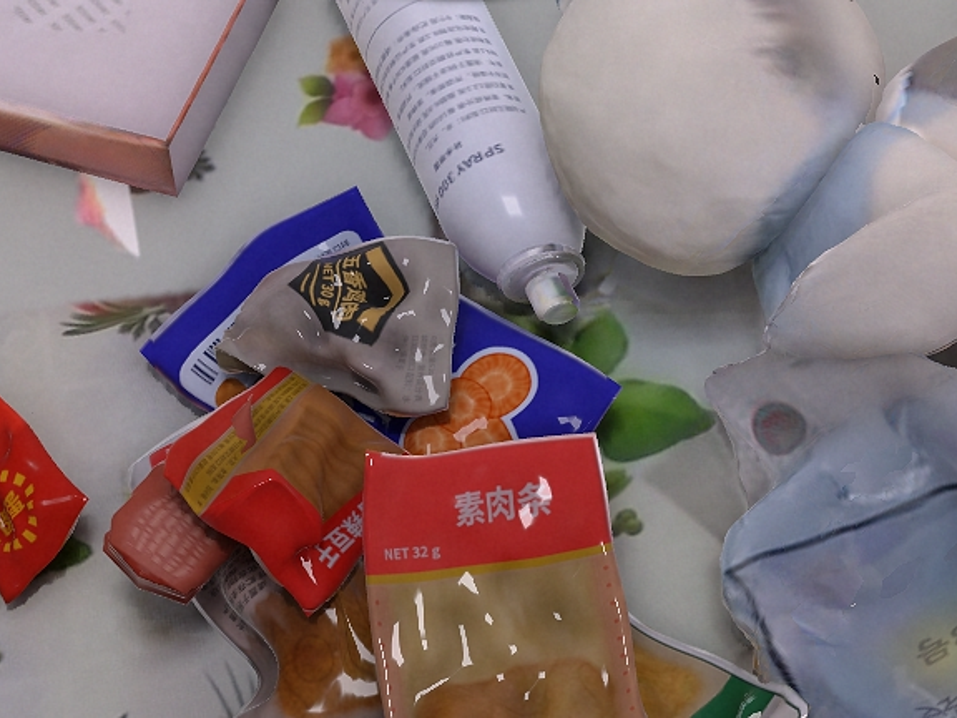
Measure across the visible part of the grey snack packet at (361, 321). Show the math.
Real size ≈ 8.0 cm
Edge pixels: (241, 310), (455, 330)
Apparent size = sqrt((455 - 241)^2 + (330 - 310)^2) = 215 px
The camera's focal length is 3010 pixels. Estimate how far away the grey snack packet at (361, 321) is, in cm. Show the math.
Depth = focal length * real size / apparent size = 3010 * 8.0 / 215 = 112.0 cm
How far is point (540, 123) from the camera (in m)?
1.08
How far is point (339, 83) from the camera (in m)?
1.20
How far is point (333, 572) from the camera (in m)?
1.04
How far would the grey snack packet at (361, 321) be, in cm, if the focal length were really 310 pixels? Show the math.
Depth = focal length * real size / apparent size = 310 * 8.0 / 215 = 11.5 cm
